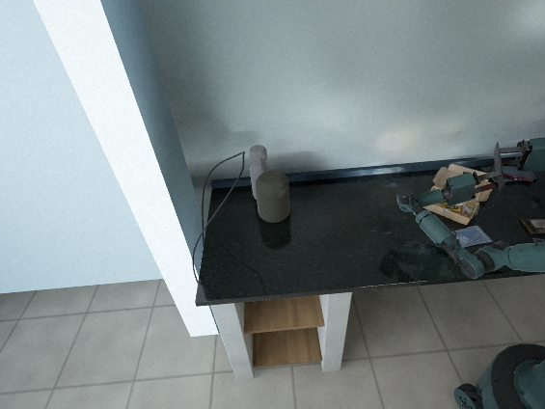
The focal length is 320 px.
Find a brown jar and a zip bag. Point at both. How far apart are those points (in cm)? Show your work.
Brown jar: at (267, 204), depth ≈ 121.6 cm
Zip bag: at (465, 237), depth ≈ 114.5 cm
Gap in the image plane ≈ 72.4 cm
Depth gap = 121.6 − 114.5 = 7.1 cm
Distance = √(gap in the image plane² + depth gap²) = √(72.4² + 7.1²) = 72.7 cm
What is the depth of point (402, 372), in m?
1.562
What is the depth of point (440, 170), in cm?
142.3
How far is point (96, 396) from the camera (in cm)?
155.6
